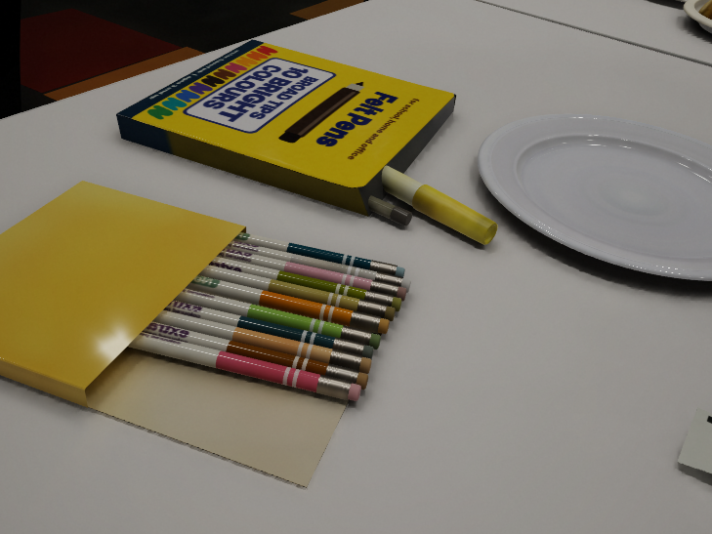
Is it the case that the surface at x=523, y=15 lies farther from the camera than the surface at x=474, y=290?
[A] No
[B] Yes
B
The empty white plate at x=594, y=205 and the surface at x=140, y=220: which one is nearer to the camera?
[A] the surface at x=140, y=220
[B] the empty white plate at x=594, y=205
A
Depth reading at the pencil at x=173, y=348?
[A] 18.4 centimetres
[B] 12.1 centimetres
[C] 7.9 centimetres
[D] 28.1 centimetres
D
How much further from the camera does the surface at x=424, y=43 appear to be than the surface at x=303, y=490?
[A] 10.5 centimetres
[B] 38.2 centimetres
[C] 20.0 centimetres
B
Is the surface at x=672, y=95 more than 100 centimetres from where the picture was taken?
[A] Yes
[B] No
B
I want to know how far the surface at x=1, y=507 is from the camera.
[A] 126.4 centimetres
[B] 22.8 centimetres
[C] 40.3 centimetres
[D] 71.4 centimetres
B
